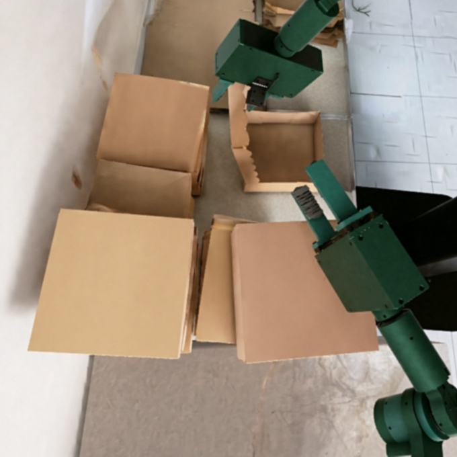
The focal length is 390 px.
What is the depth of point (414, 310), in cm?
125.3
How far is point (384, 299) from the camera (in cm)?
39.4
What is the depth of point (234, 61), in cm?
57.8
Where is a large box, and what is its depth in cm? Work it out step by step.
Position in the image: (89, 298)
Edges: (43, 279), (188, 291)
Size in the image = √((188 - 43)² + (291 - 279)²) = 145 px
True size ≈ 20.6 cm
Depth = focal length × true size / size in the image = 390 × 20.6 / 145 = 55.4 cm
